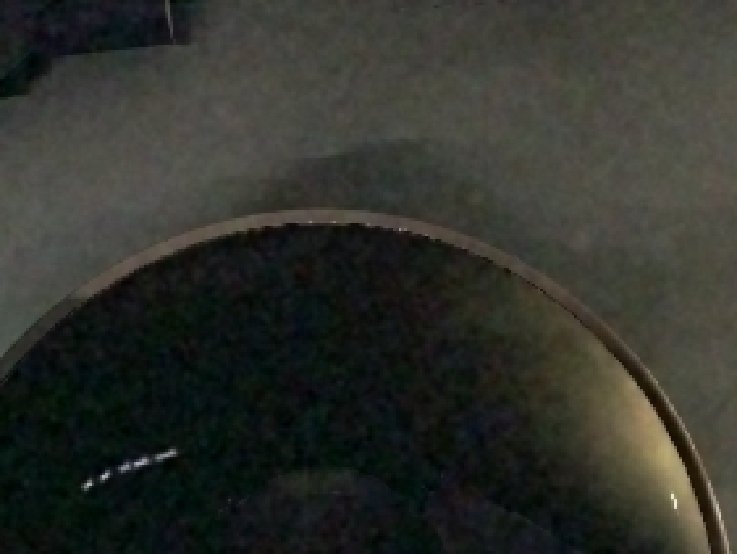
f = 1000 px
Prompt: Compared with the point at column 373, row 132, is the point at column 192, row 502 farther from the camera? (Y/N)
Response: N.

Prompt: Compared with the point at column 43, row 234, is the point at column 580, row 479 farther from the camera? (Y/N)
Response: N.

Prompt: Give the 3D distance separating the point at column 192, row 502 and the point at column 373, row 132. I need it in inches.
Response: Approximately 6.2 in.

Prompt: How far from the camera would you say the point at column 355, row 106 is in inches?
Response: Approximately 11.0 in.

